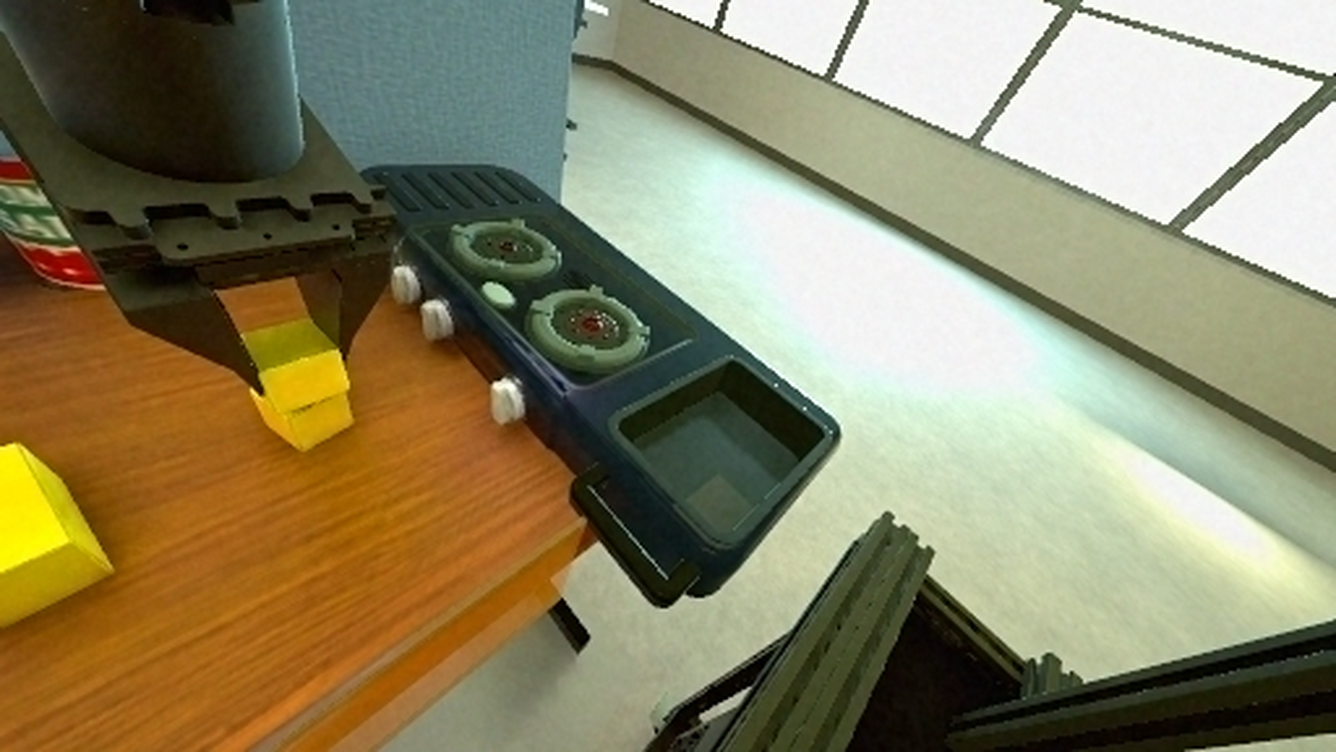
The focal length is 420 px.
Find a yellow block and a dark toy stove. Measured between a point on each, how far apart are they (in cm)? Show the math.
Yellow block: pixel (296, 369), depth ≈ 19.3 cm
Dark toy stove: pixel (635, 406), depth ≈ 27.0 cm
Offset in the image plane ≈ 15.1 cm
Depth offset = 27.0 − 19.3 = 7.7 cm
Distance = √(offset in the image plane² + depth offset²) = √(15.1² + 7.7²) = 16.9 cm
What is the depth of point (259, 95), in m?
0.125
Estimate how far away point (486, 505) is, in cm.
24.1
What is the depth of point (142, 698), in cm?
15.4
